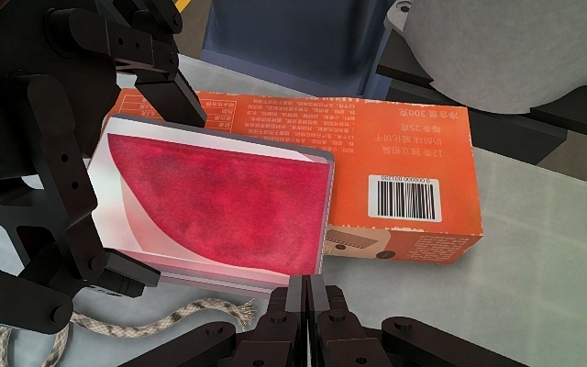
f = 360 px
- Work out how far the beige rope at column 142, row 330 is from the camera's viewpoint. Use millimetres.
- That's 216 mm.
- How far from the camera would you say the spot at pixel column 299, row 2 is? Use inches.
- About 16.2 in.
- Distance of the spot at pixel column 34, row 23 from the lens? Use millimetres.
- The depth is 105 mm.
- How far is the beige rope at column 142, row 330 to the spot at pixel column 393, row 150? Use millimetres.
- About 183 mm, straight-line.
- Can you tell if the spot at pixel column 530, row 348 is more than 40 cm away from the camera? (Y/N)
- N
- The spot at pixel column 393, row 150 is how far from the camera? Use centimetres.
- The camera is 21.5 cm from the spot at pixel column 393, row 150.
